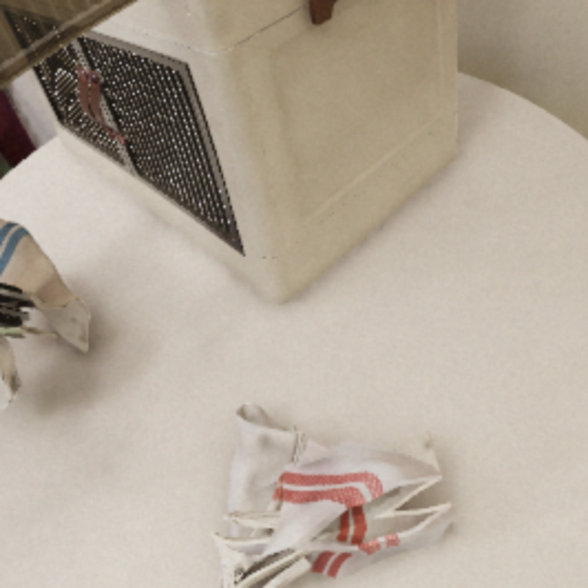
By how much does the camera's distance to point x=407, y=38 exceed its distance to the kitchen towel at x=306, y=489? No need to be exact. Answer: 11 centimetres
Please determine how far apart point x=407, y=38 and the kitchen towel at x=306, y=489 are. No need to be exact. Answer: 39 centimetres
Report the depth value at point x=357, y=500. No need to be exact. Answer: 37 centimetres
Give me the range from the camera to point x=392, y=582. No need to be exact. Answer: 40 centimetres
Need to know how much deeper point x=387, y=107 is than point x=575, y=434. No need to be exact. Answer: 8 centimetres
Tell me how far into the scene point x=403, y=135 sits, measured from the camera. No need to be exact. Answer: 58 centimetres
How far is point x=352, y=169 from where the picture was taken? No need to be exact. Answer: 54 centimetres
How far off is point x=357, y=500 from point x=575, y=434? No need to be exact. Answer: 22 centimetres
